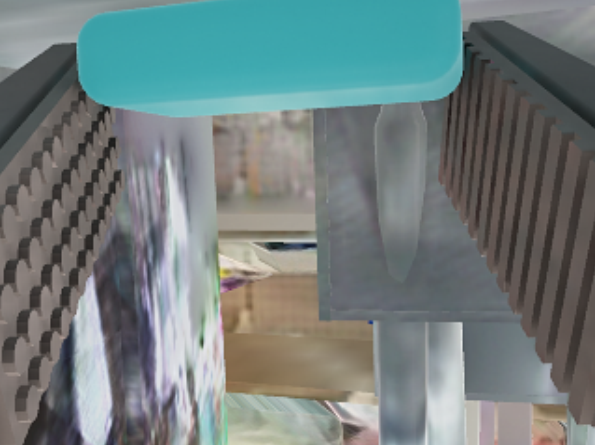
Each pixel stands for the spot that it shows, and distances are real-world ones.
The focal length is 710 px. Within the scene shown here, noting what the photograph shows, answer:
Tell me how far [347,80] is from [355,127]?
0.207 feet

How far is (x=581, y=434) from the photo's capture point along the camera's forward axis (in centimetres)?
16.1

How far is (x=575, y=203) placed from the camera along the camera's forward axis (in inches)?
2.42

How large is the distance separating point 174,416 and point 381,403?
12.8cm

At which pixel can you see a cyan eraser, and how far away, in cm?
(347, 62), 7.4 cm

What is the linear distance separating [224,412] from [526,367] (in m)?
0.157

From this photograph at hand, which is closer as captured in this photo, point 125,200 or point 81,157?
point 81,157

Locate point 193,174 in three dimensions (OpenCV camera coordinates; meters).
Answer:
(-0.041, -0.019, 0.278)

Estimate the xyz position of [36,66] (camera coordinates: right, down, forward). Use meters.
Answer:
(-0.032, -0.019, 0.086)

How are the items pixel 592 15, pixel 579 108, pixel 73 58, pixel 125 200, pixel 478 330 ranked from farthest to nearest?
1. pixel 125 200
2. pixel 478 330
3. pixel 592 15
4. pixel 73 58
5. pixel 579 108

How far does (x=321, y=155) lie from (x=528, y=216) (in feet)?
0.236

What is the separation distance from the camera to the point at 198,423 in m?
0.279

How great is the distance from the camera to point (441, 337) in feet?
0.491

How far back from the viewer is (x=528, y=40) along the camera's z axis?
0.291 feet

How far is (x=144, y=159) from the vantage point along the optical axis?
0.772 ft

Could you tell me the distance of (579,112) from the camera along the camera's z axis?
6.7cm

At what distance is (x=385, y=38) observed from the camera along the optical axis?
0.239 ft

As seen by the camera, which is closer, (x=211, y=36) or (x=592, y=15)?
(x=211, y=36)
